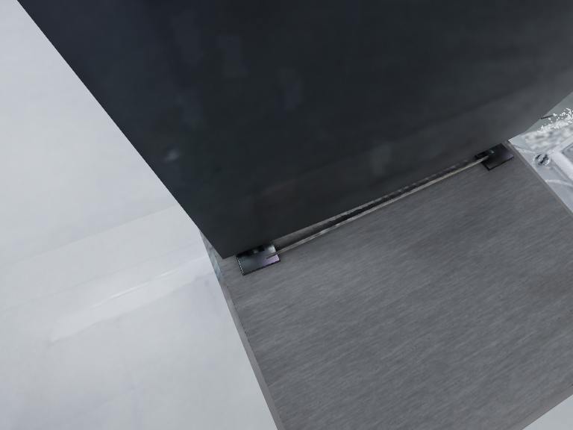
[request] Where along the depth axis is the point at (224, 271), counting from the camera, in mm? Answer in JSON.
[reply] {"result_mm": 568}
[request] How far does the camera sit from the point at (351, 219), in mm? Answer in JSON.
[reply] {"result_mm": 599}
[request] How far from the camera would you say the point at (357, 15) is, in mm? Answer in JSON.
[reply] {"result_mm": 202}
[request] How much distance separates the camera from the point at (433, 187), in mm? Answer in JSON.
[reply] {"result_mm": 648}
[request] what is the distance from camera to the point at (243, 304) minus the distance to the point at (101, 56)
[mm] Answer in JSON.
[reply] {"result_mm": 384}
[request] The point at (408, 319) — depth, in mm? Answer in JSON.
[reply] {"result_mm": 536}
